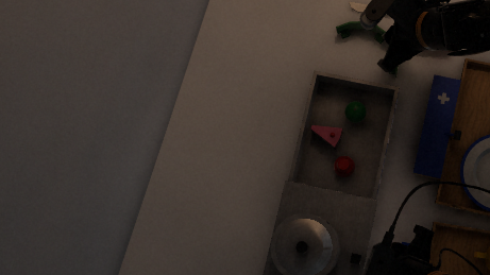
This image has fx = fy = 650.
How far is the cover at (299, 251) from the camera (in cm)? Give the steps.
Real size ≈ 9.3 cm
Endpoints: (280, 271), (328, 224)
Apparent size = √((328 - 280)² + (271 - 224)²) = 67 px
Distance from the camera = focal length × real size / apparent size = 650 × 9.3 / 67 = 90.2 cm
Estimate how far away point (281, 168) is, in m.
1.04
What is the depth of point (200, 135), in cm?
106.5
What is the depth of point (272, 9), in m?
1.10
